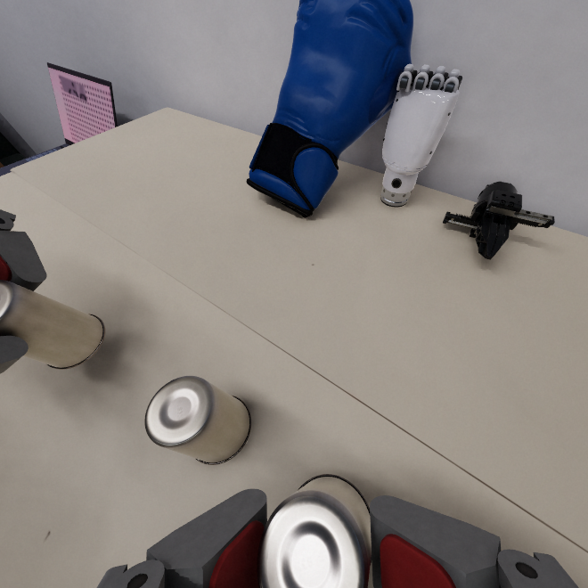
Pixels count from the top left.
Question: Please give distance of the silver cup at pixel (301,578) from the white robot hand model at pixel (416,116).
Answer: Measured in 3D, the distance from the silver cup at pixel (301,578) to the white robot hand model at pixel (416,116) is 45.3 cm.

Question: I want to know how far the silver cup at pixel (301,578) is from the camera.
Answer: Relative to the camera, the silver cup at pixel (301,578) sits at a depth of 9.0 cm.

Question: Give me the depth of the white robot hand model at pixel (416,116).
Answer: The distance between the camera and the white robot hand model at pixel (416,116) comes out to 33.2 cm.

